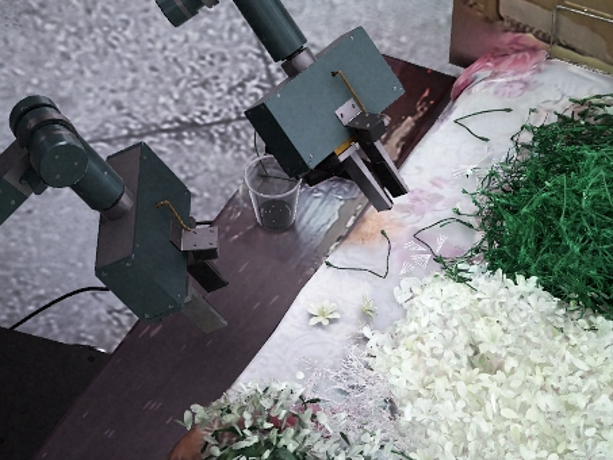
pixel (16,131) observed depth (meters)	2.1
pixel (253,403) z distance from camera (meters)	2.2
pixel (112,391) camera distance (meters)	2.7
